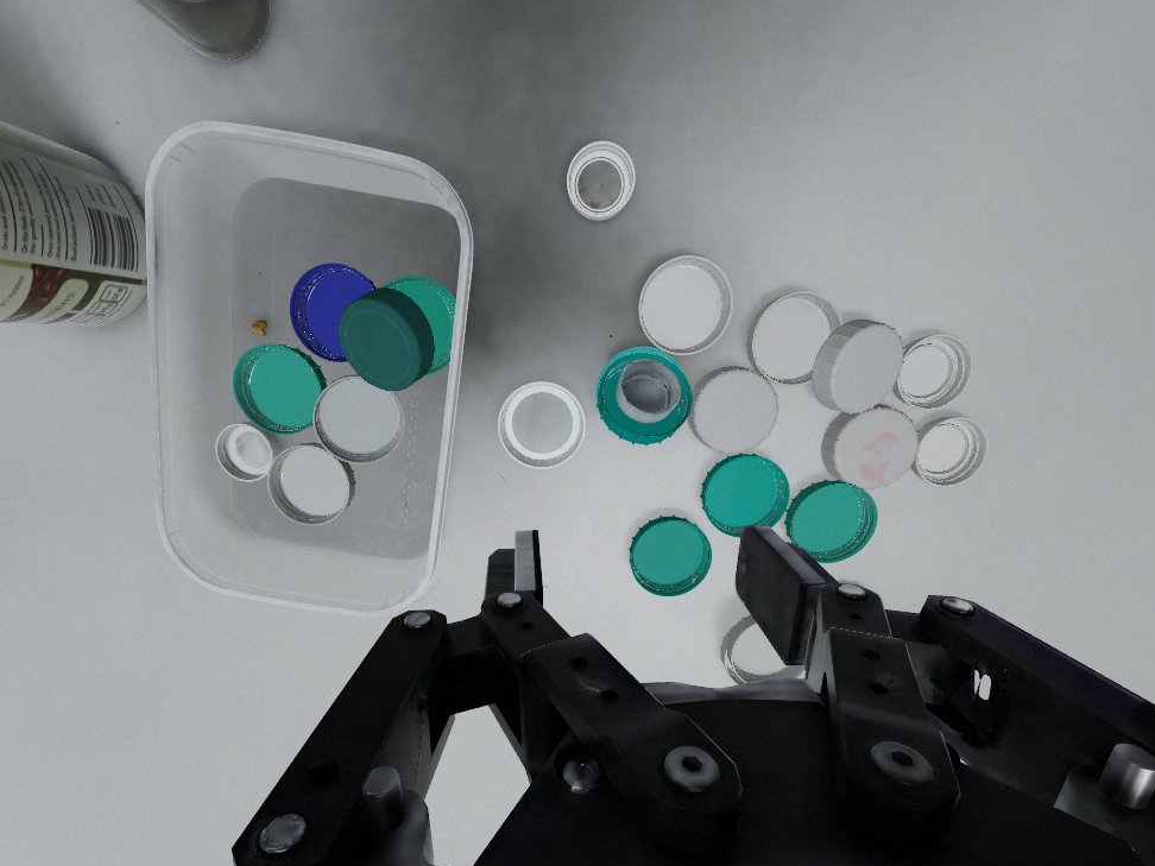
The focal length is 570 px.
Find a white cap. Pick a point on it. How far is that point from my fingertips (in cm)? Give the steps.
Where the fingertips would meet: at (636, 556), depth: about 17.0 cm
White cap: at (863, 438), depth: about 26.4 cm
Ahead = object depth - fingertip depth = 26.4 - 17.0 = 9.4 cm
Right of the fingertips: about 12.0 cm
Down from the fingertips: about -4.8 cm
Total distance = sqrt(ahead^2 + right^2 + down^2) = sqrt(9.4^2 + 12.0^2 + (-4.8)^2) = 16.0 cm
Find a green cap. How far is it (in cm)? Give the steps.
Position in the image: (849, 528)
Edges: (797, 494), (866, 543)
Span in pixels = sqrt((866 - 797)^2 + (543 - 494)^2) = 85 px
Actual span: about 4.1 cm
Distance from the camera = focal length * actual span / span in pixels = 570 * 4.1 / 85 = 27.5 cm
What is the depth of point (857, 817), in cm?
6.9
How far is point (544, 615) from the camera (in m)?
0.114
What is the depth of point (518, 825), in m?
0.073
